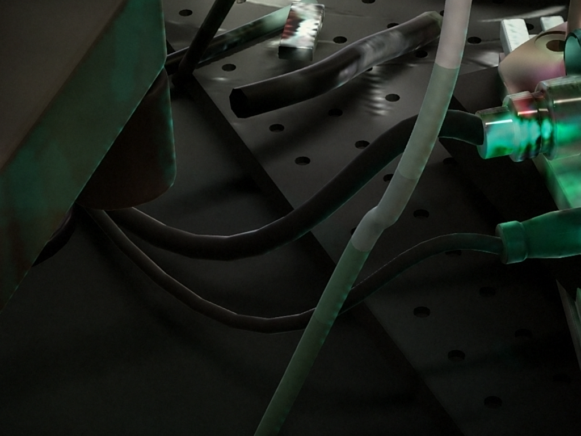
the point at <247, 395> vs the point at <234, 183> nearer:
the point at <247, 395>
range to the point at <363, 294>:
54.6 centimetres
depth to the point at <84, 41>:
31.1 centimetres
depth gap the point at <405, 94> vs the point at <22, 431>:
13.5 centimetres
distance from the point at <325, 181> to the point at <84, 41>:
36.8 centimetres
